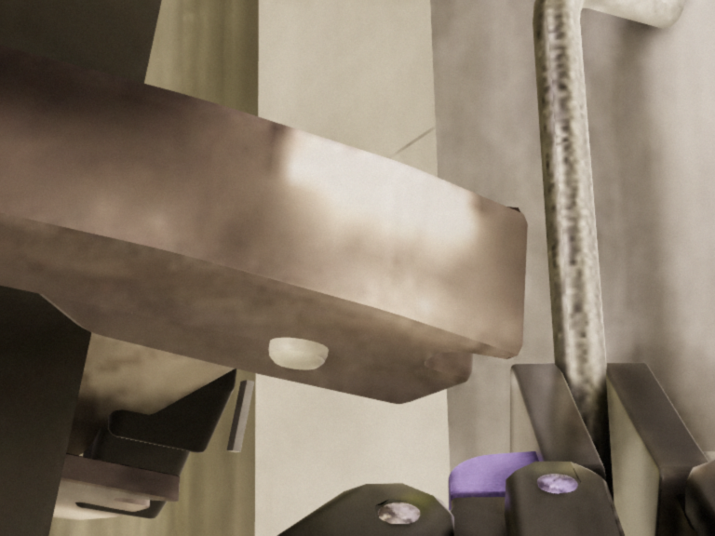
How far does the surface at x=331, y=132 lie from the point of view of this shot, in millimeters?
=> Approximately 752 millimeters.
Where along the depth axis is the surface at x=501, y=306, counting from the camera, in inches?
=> Approximately 3.5 inches.
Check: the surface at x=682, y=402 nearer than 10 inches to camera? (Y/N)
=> Y.
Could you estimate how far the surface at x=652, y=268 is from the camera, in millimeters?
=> Approximately 188 millimeters.
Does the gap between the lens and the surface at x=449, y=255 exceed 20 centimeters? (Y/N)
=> N.
